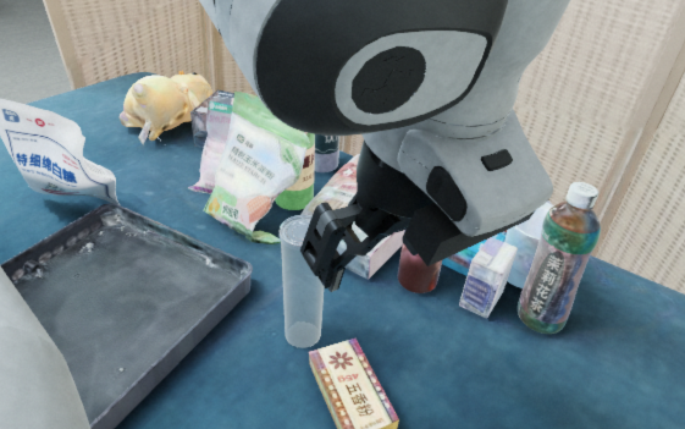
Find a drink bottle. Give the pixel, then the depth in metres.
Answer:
(567, 243), 0.547 metres

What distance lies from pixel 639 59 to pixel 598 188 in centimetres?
32.9

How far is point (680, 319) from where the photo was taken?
66.5cm

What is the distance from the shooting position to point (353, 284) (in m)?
0.69

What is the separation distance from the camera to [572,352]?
0.61 m

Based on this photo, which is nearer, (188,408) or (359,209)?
(359,209)

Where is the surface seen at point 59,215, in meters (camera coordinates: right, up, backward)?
(-0.442, -0.001, -0.776)

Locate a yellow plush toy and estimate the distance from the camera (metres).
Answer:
(150,106), 0.935 metres

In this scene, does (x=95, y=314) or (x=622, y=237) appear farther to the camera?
(x=622, y=237)

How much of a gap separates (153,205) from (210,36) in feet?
2.87

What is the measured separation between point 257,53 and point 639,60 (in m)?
1.16

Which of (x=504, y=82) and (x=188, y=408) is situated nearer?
(x=504, y=82)

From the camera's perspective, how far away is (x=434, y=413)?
1.765ft

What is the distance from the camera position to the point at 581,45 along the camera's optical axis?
1159 millimetres

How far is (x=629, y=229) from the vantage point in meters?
1.17

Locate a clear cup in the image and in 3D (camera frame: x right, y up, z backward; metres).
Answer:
(305, 333), at (-0.042, -0.138, -0.578)

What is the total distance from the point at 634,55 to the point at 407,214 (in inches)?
40.20

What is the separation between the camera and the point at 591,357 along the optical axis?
60.8cm

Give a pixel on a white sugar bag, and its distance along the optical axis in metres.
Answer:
(57, 165), 0.693 metres

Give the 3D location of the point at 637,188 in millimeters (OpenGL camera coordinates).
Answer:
(698, 61, -1138)

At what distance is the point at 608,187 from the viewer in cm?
121.5
